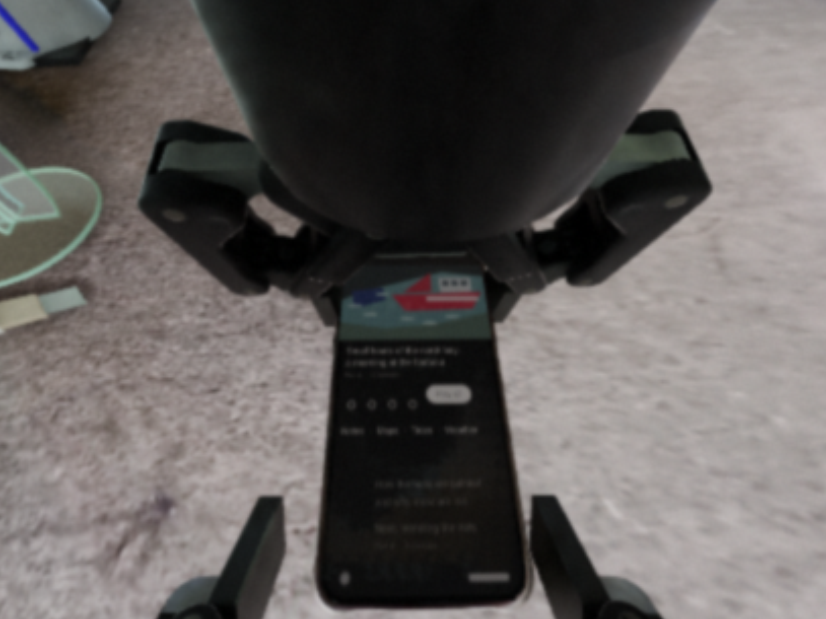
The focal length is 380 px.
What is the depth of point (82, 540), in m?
0.203
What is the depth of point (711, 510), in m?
0.209
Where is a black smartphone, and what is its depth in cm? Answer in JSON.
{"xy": [445, 494], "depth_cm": 13.7}
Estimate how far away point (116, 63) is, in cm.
46.2
